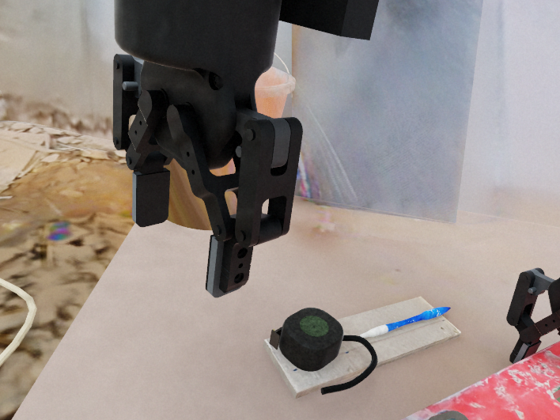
Question: distance camera the black tape measure at pixel (315,344)
Answer: ~15.9 inches

Question: I'm checking: the surface at (427,138) further than 10 inches from the camera? Yes or no?
Answer: yes

Question: Tell me the depth offset from the surface at (239,80) to the surface at (542,376).
Answer: ~7.5 inches

Question: Say how far the black tape measure at pixel (315,344) is from the surface at (542,376).
Answer: ~8.5 inches

Question: I want to know how far the surface at (418,319) is from the camera.
Answer: ~19.6 inches

